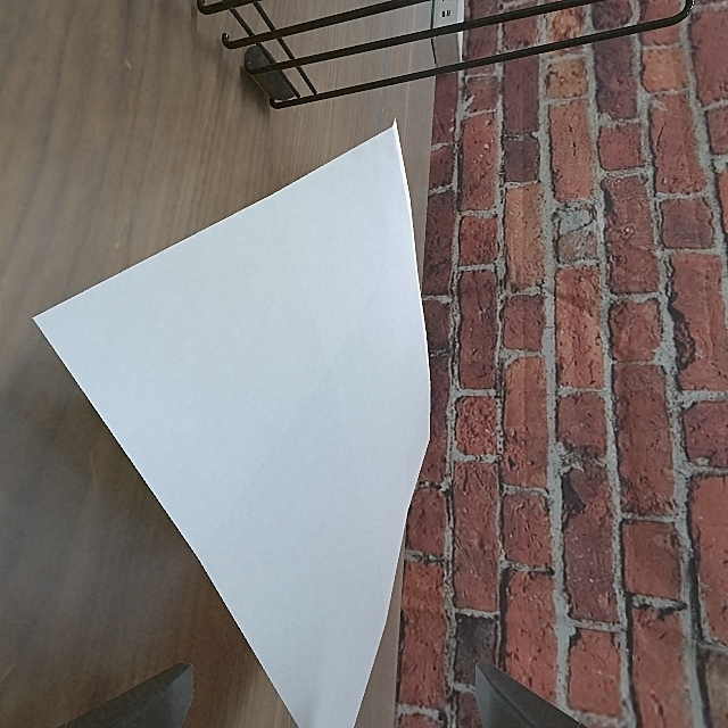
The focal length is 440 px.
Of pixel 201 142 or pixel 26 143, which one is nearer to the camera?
pixel 26 143

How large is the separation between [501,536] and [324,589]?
50.6cm

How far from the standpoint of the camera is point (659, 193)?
637 mm

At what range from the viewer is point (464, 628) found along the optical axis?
570mm

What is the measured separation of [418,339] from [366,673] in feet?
0.57

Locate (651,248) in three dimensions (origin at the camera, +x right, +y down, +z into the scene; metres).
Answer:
(0.397, -0.160, 0.610)

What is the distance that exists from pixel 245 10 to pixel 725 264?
0.63m

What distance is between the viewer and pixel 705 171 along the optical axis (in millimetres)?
625

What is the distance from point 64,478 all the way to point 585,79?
896mm

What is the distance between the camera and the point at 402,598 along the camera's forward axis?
60.3 centimetres

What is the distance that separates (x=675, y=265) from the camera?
1.938 ft

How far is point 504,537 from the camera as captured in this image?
0.59 m

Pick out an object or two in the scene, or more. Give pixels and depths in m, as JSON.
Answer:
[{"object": "black wire file holder", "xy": [255, 67], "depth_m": 0.235}, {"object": "white rectangular sheet", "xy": [253, 446], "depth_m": 0.106}]

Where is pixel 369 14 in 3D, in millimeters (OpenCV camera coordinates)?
(2, -152, 192)

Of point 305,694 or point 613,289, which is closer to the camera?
point 305,694

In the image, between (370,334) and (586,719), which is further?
(586,719)

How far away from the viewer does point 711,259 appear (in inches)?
22.83

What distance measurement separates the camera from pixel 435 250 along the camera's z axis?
723 mm
